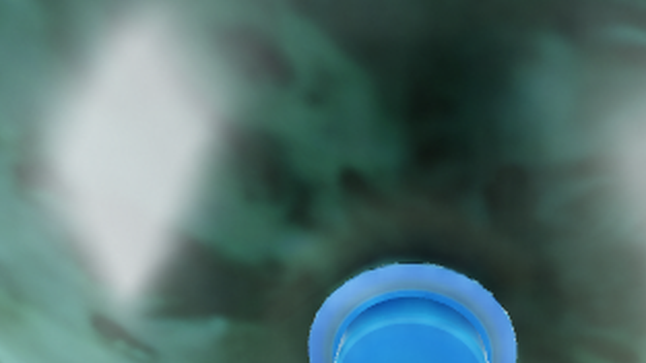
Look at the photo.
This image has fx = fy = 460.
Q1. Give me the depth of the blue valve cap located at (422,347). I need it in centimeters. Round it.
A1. The distance between the lens and the blue valve cap located at (422,347) is 10 cm.

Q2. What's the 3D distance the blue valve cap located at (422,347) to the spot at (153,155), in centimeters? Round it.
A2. In the real scene, the blue valve cap located at (422,347) and the spot at (153,155) are separated by 7 cm, point to point.

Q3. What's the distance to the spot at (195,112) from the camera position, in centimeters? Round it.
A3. The spot at (195,112) lies at roughly 9 cm from the camera.

